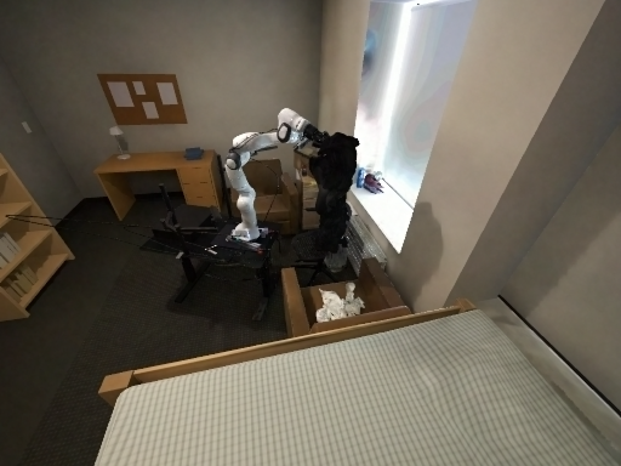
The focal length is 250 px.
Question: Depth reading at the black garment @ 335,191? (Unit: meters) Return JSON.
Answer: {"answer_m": 1.49}

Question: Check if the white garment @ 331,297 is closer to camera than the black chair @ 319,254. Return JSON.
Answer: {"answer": true}

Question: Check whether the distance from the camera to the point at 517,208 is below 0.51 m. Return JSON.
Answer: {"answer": false}

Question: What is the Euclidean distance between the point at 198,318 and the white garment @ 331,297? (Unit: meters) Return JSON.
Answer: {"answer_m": 1.31}

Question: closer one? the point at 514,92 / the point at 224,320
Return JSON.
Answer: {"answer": "point at 514,92"}

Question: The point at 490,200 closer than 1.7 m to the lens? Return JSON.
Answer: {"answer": true}

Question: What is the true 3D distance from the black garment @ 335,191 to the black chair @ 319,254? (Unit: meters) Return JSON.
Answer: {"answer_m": 1.04}

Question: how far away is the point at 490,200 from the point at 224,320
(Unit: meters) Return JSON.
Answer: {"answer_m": 2.22}

